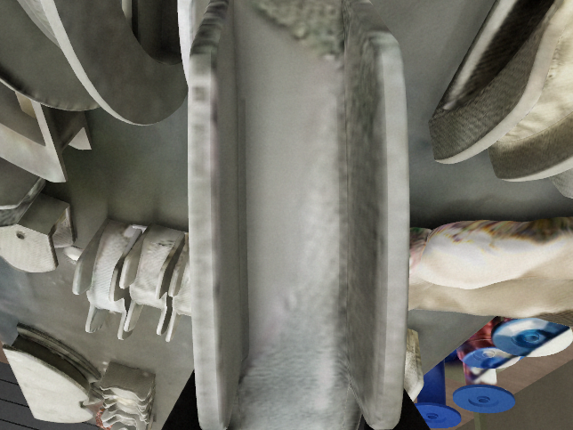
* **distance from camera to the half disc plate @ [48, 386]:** 55 cm
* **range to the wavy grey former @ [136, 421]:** 60 cm
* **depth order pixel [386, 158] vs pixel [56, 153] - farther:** Pixel [56, 153]
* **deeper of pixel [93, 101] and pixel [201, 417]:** Pixel [93, 101]
